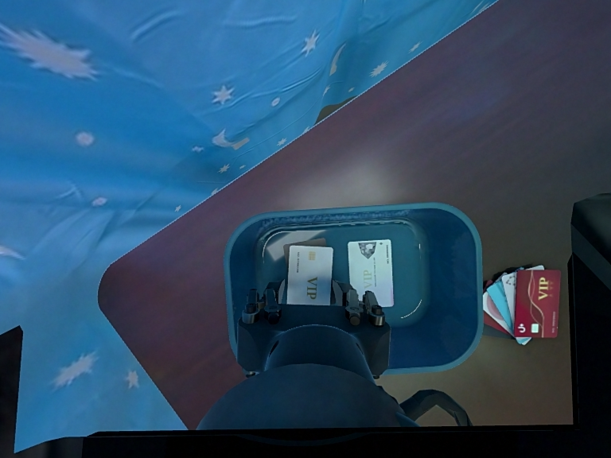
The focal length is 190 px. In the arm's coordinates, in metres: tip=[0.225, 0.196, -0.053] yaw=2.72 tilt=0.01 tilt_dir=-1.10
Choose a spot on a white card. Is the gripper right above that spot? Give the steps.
White card: pixel (313, 265)
Where the gripper would land: (308, 279)
Offset right in the image ≈ 0.005 m
Offset up in the image ≈ 0.018 m
Image right, in the arm's axes = (cos(yaw), sin(yaw)) = (cos(2.72), sin(2.72)) = (-0.912, 0.409)
Image up, in the arm's axes = (-sin(yaw), cos(yaw)) = (-0.409, -0.912)
Move = offset right × image right + offset up × image up = 0.005 × (-0.912, 0.409) + 0.018 × (-0.409, -0.912) = (-0.012, -0.014) m
Target = tip + move = (0.225, 0.196) + (-0.012, -0.014) = (0.213, 0.182) m
Distance to move = √((-0.012)² + (-0.014)²) = 0.018 m
Lined up (within 0.02 m)? 0.018 < 0.02, so yes
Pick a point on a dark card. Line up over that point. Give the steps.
Dark card: pixel (286, 248)
Where the gripper would land: (308, 279)
Offset right in the image ≈ -0.028 m
Offset up in the image ≈ 0.039 m
Image right, in the arm's axes = (cos(yaw), sin(yaw)) = (cos(2.72), sin(2.72)) = (-0.912, 0.409)
Image up, in the arm's axes = (-sin(yaw), cos(yaw)) = (-0.409, -0.912)
Move = offset right × image right + offset up × image up = -0.028 × (-0.912, 0.409) + 0.039 × (-0.409, -0.912) = (0.010, -0.047) m
Target = tip + move = (0.225, 0.196) + (0.010, -0.047) = (0.235, 0.149) m
Distance to move = √(0.010² + (-0.047)²) = 0.048 m
Already lined up (within 0.02 m)? 0.048 ≥ 0.02, so no
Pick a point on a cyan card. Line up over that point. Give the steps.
Cyan card: pixel (500, 296)
Where the gripper would land: (308, 279)
Offset right in the image ≈ 0.244 m
Offset up in the image ≈ -0.018 m
Image right, in the arm's axes = (cos(yaw), sin(yaw)) = (cos(2.72), sin(2.72)) = (-0.912, 0.409)
Image up, in the arm's axes = (-sin(yaw), cos(yaw)) = (-0.409, -0.912)
Move = offset right × image right + offset up × image up = 0.244 × (-0.912, 0.409) + (-0.018) × (-0.409, -0.912) = (-0.215, 0.116) m
Target = tip + move = (0.225, 0.196) + (-0.215, 0.116) = (0.010, 0.312) m
Distance to move = √((-0.215)² + 0.116²) = 0.244 m
Already lined up (within 0.02 m)? 0.244 ≥ 0.02, so no
